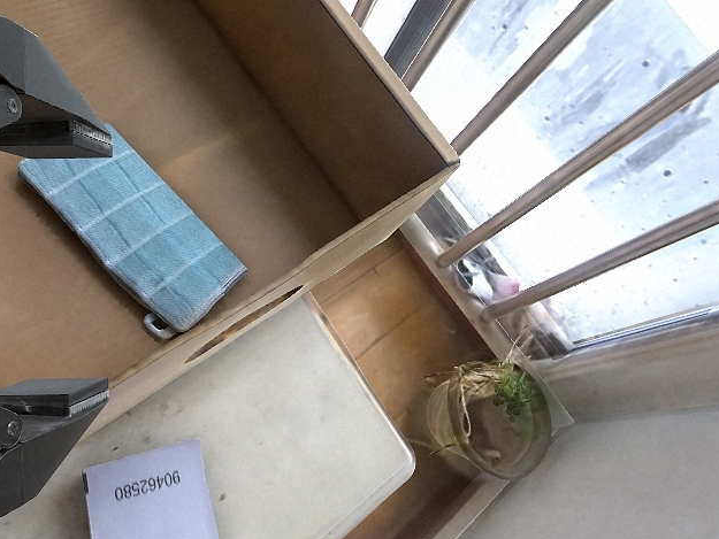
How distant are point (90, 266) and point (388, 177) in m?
0.19

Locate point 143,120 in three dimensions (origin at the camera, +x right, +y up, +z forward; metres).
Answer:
(-0.145, 0.100, 0.333)

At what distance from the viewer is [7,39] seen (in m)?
0.10

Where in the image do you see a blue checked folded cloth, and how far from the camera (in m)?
(101, 194), 0.293 m

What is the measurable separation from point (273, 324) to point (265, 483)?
3.72 inches

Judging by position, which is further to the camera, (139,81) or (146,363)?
(139,81)

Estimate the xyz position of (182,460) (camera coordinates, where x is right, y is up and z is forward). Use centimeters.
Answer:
(-8.9, -9.6, 24.8)

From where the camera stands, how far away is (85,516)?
0.25 m

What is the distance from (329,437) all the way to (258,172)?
183 millimetres

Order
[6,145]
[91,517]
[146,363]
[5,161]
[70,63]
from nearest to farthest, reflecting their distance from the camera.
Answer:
[6,145]
[146,363]
[91,517]
[5,161]
[70,63]

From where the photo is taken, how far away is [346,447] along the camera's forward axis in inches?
12.37

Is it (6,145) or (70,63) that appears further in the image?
(70,63)

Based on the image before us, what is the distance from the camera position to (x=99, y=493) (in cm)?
23.1

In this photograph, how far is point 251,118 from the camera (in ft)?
1.19

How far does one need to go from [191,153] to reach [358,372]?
0.18 metres

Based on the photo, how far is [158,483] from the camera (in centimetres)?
24.1

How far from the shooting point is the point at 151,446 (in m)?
0.28

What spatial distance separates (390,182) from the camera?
1.050ft
